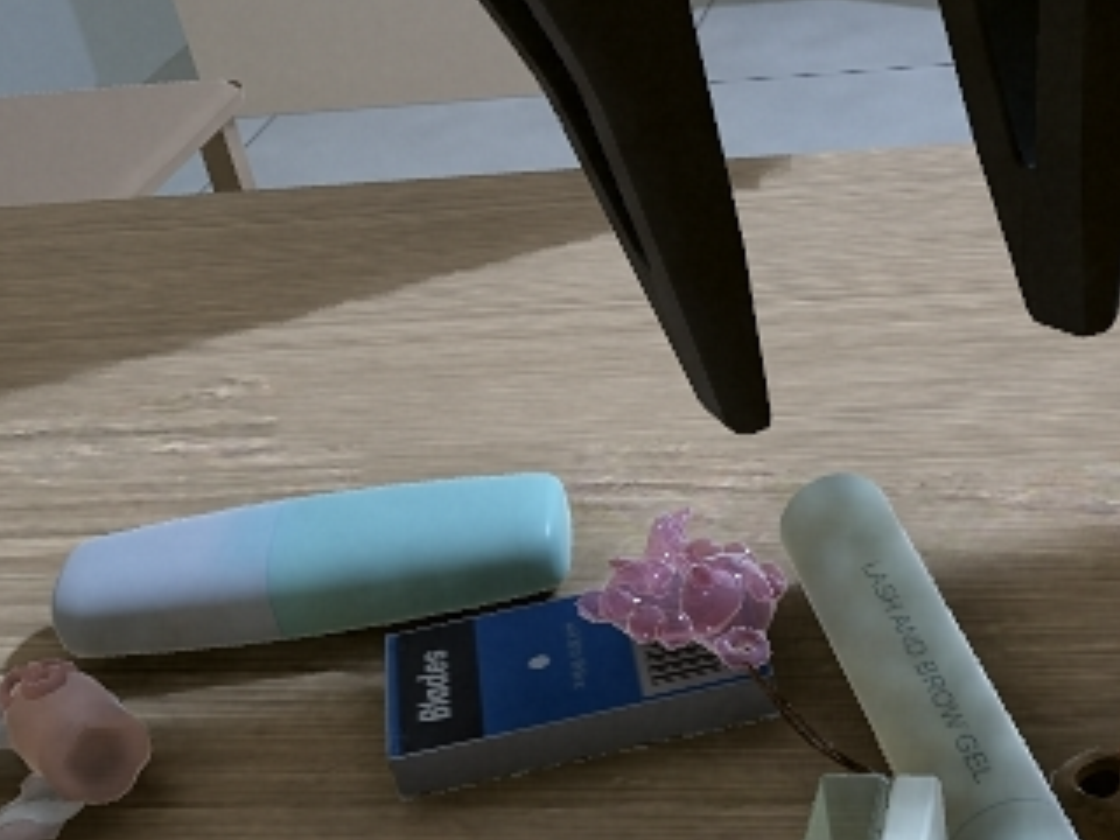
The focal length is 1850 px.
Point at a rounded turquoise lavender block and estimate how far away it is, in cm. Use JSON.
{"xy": [467, 540], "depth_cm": 26.3}
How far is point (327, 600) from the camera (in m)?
0.262
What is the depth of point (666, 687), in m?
0.240
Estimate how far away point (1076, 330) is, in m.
0.162
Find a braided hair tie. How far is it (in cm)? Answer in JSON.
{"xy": [75, 740], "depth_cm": 23.6}
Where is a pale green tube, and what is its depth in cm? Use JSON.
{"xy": [848, 523], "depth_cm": 24.9}
